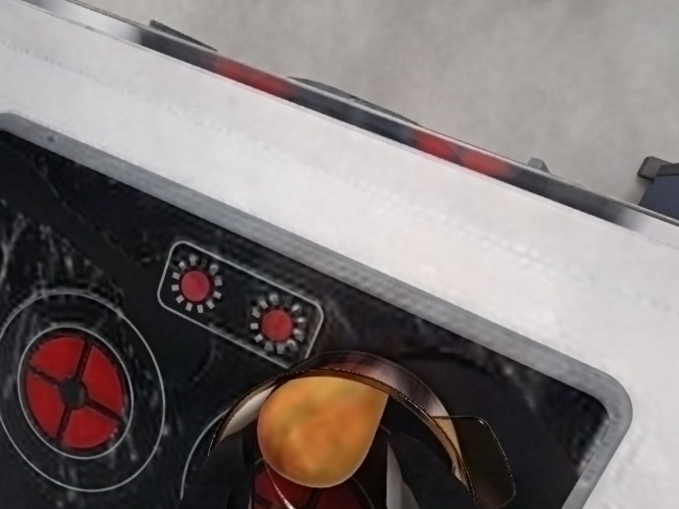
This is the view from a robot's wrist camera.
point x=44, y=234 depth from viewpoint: 21.8 centimetres
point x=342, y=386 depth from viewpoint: 17.2 centimetres
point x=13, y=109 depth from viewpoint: 22.1 centimetres
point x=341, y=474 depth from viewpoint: 17.5 centimetres
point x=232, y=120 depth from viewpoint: 20.1 centimetres
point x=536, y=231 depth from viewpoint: 18.2 centimetres
